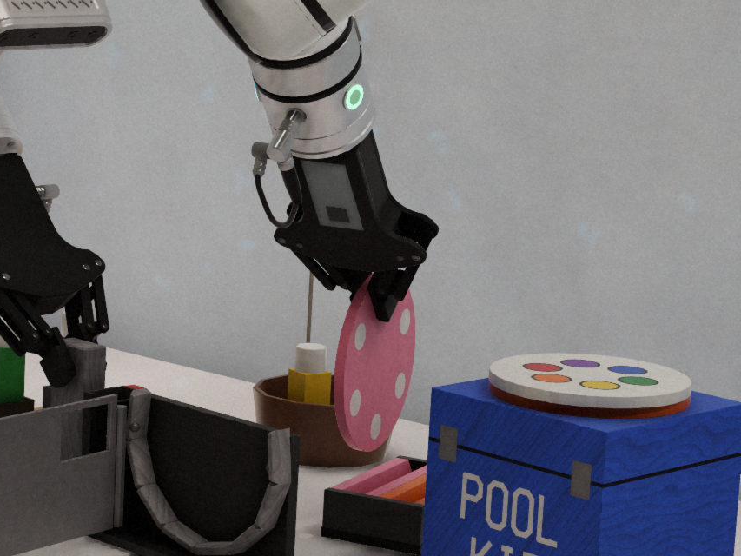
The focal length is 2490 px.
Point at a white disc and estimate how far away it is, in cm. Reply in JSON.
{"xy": [588, 383], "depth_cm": 126.5}
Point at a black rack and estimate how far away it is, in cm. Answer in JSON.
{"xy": [122, 484], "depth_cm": 137.4}
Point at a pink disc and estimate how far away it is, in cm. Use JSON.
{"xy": [366, 349], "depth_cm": 140.1}
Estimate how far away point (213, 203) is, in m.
1.818
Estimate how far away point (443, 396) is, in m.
1.288
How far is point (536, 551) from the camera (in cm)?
125.2
